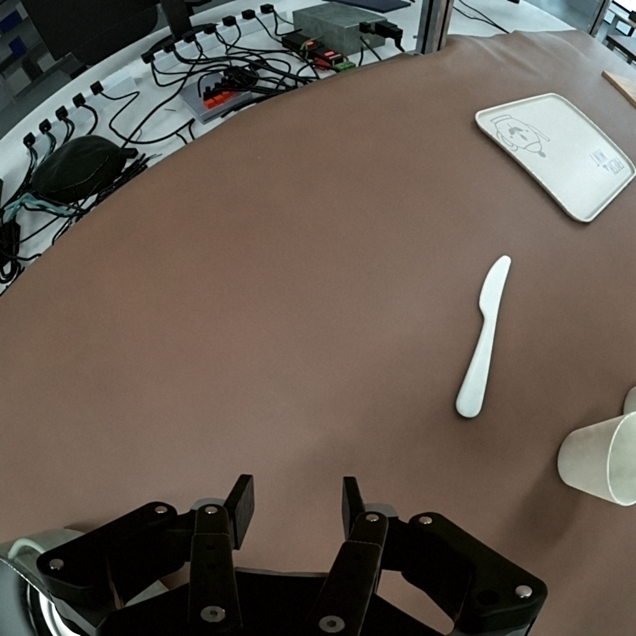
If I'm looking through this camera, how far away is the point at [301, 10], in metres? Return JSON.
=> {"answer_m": 0.451}
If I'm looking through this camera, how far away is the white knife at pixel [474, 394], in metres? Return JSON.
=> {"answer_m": 0.253}
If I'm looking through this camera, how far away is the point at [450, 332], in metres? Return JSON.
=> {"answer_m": 0.280}
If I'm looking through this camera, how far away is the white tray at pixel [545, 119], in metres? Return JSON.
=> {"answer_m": 0.382}
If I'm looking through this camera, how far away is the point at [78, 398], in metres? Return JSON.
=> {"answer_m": 0.273}
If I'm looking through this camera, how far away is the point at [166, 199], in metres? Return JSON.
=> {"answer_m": 0.347}
